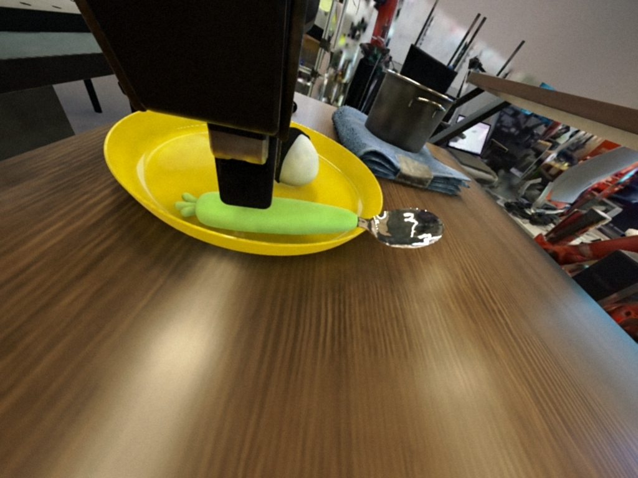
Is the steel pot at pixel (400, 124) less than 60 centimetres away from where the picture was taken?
Yes
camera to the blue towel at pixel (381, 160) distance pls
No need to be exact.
24 centimetres
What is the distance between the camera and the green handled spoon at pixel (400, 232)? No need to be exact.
14 centimetres
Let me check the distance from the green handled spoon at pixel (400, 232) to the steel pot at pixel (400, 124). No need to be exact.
19 centimetres
